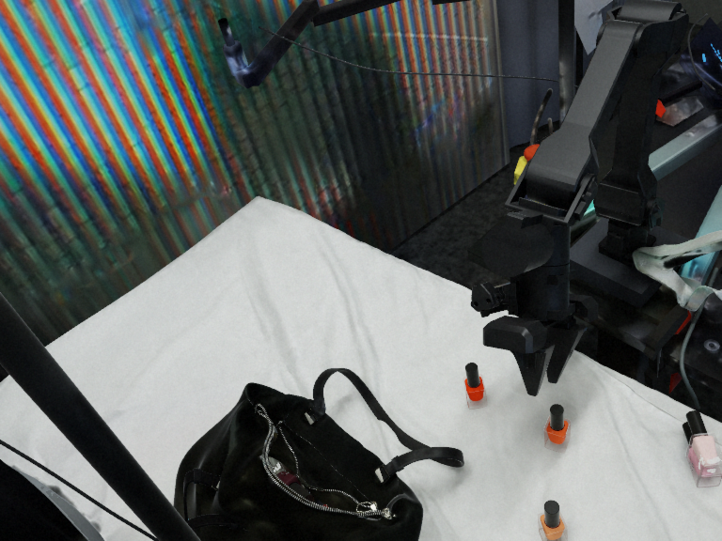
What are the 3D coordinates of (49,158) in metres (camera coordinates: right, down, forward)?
(-0.660, -0.238, 1.536)

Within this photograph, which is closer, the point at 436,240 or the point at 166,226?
the point at 166,226

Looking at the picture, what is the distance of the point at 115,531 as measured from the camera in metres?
0.990

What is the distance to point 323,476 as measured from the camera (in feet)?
3.102

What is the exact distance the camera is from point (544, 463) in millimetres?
937

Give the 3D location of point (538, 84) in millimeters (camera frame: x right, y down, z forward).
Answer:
(629, -662, 2574)

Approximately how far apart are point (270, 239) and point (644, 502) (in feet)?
2.557

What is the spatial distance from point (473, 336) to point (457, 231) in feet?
4.463

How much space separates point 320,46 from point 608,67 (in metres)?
1.142

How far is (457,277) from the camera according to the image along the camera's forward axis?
2287 mm

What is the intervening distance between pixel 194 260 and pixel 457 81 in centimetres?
119.6

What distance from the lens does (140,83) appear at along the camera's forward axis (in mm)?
1585

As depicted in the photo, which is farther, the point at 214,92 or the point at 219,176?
the point at 219,176

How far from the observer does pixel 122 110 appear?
1.589 metres

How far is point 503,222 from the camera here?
4.344 ft

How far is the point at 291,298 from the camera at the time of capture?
1.234m

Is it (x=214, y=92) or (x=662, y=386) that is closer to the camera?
(x=662, y=386)
